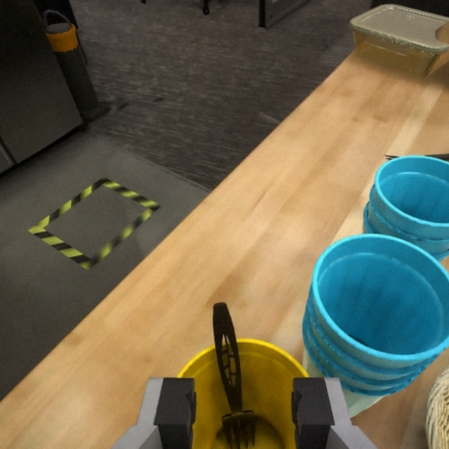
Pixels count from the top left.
Measured left/right from the fingertips, the blue cup at (381, 313) sits 4 in right.
Only counting the approach direction, the blue cup at (381, 313) is forward of the fingertip plane by 4 in.
Horizontally, the fork at (220, 318) is offset from the gripper to the left.
The lateral offset of the surface at (156, 298) from the gripper fingertips is 4 in left.
